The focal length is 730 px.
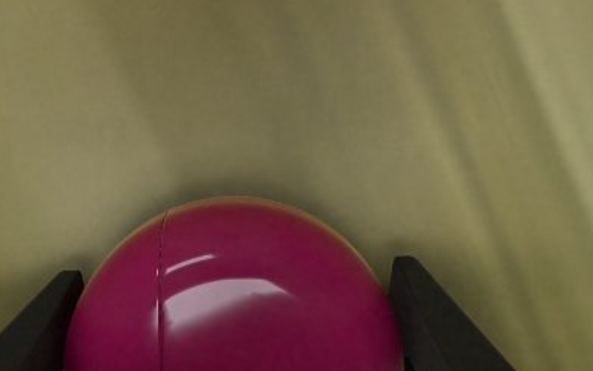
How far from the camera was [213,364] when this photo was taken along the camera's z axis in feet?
0.321

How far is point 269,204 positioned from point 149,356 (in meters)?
0.027

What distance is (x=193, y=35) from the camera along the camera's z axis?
11.5 centimetres

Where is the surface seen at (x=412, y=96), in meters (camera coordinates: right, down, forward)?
(0.019, -0.014, 0.118)

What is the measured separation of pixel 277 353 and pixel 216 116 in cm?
4.0

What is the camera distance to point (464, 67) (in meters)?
0.117

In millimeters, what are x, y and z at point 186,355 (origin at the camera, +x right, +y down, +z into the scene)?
(-15, 23, 98)

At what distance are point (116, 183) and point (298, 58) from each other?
3.6 centimetres

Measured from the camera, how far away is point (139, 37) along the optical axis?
0.375ft

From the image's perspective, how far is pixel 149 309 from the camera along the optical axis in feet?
0.318

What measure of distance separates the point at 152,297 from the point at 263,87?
0.127 feet

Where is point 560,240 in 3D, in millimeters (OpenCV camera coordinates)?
(43, 9, 123)

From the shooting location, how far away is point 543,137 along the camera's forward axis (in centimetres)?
12.0

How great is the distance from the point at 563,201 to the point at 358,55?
4.1 cm

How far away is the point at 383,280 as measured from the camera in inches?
4.81

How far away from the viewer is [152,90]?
0.380 feet

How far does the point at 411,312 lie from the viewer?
10.1 cm

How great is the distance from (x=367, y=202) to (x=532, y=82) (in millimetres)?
33

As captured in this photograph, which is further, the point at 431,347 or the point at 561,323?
the point at 561,323

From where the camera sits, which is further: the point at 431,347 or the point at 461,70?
the point at 461,70

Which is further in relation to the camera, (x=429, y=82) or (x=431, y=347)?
(x=429, y=82)
